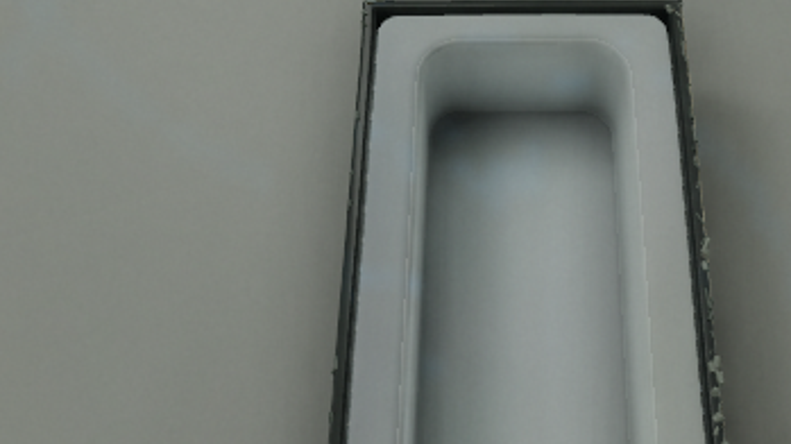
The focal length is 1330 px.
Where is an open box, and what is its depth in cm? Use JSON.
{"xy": [486, 250], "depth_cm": 19.2}
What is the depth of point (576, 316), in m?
0.186
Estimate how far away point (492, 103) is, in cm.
20.4
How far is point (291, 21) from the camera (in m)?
0.220
